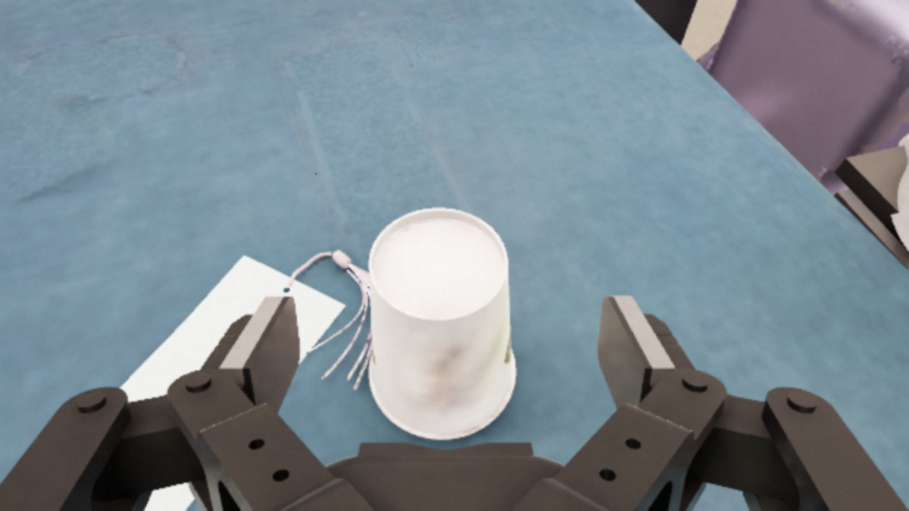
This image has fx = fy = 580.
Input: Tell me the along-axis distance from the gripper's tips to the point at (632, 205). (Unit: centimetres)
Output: Roughly 19.9 cm
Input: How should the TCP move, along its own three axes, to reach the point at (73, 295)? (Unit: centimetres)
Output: Left 20.7 cm, down 6.4 cm, forward 13.6 cm
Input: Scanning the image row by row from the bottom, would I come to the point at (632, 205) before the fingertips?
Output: No
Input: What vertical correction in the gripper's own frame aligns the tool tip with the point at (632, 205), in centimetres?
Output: Down 3.3 cm
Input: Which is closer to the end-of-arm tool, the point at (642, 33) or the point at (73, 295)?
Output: The point at (73, 295)
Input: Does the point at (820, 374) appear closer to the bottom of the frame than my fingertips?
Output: Yes
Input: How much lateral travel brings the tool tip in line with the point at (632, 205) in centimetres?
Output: Right 11.3 cm
